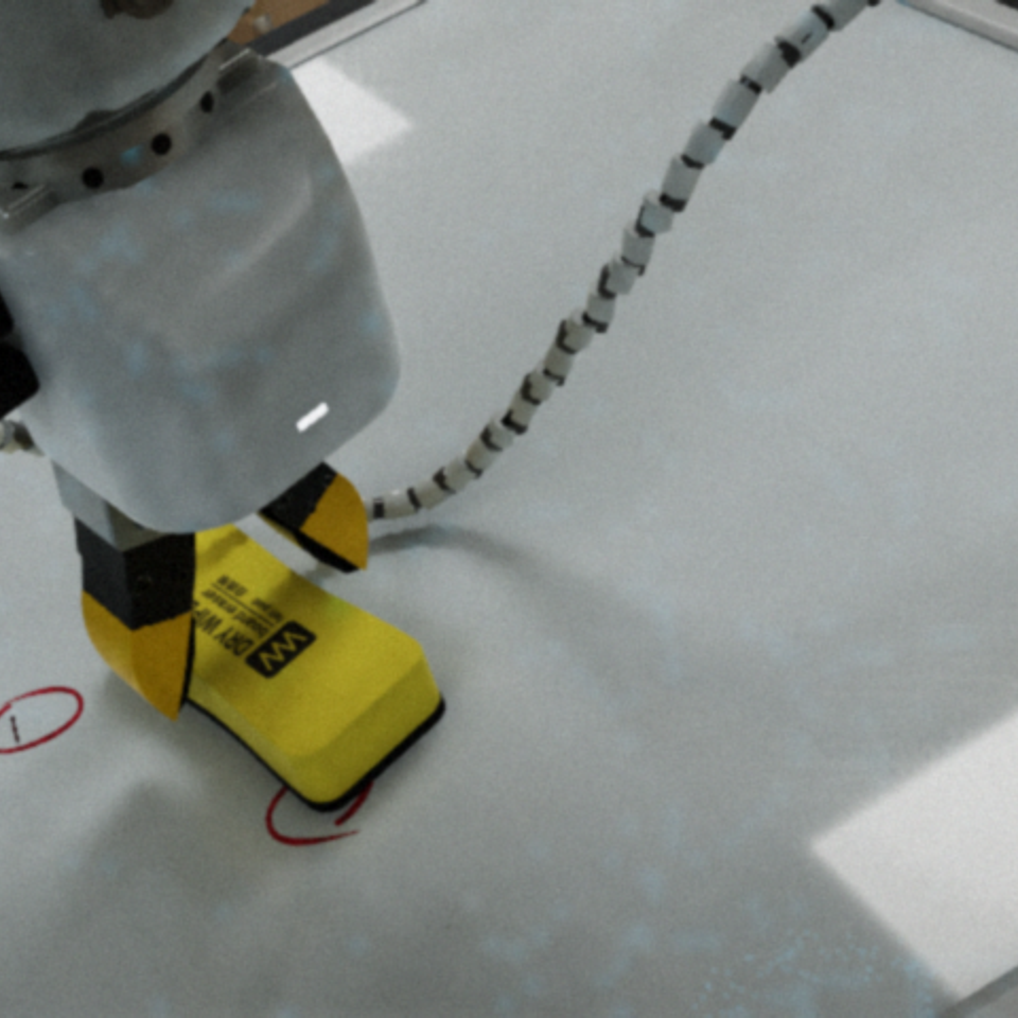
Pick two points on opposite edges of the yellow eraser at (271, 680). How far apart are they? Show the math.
Physical size ~ 5.2 cm
Edges: (227, 732), (341, 599)
Size in the image = sqrt((341 - 227)**2 + (732 - 599)**2) = 175 px
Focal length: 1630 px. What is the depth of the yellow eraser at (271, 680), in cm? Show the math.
Depth = focal length * physical size / size in the image = 1630 * 5.2 / 175 = 48.4 cm
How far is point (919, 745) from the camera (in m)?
0.41
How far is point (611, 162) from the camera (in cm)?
65.2
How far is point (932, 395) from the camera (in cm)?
50.1
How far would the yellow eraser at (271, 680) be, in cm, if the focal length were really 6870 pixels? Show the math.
Depth = focal length * physical size / size in the image = 6870 * 5.2 / 175 = 204.1 cm
